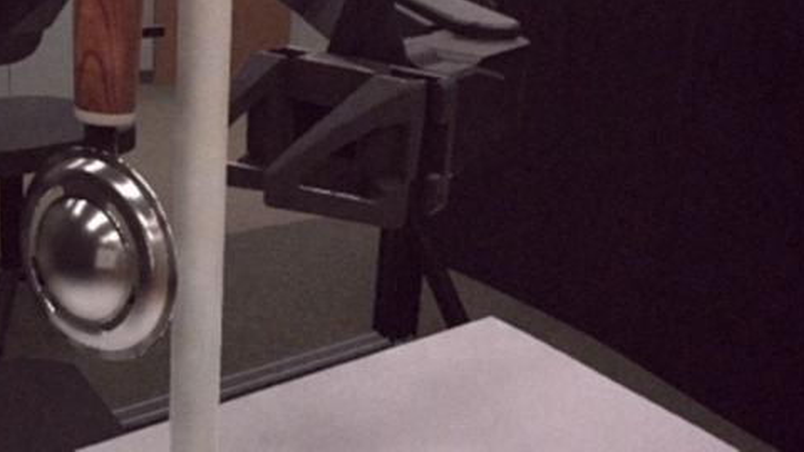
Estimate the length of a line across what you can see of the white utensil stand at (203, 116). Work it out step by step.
True size ≈ 1.8 cm
Edges: (176, 116), (227, 117)
Apparent size = sqrt((227 - 176)^2 + (117 - 116)^2) = 51 px
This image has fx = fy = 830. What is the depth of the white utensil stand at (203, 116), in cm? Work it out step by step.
Distance from the camera = focal length * true size / apparent size = 830 * 1.8 / 51 = 29.3 cm
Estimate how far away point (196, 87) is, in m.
0.294
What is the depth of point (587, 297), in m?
2.101
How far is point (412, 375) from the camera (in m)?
0.696
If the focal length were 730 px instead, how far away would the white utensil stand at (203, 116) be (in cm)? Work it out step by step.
Distance from the camera = focal length * true size / apparent size = 730 * 1.8 / 51 = 25.8 cm
